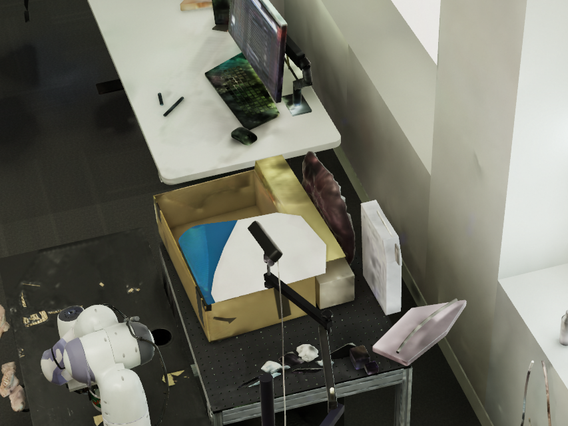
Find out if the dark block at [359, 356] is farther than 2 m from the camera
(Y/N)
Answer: Y
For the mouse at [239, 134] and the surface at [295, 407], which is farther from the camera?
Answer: mouse at [239, 134]
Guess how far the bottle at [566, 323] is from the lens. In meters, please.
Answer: 4.06
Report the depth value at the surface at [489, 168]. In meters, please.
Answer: 4.22
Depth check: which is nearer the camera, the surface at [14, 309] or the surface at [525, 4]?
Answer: surface at [525, 4]
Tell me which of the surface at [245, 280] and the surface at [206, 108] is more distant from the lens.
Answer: surface at [206, 108]
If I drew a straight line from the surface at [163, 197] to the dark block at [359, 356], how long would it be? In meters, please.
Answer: 0.87
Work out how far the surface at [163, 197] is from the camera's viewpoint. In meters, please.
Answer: 4.32
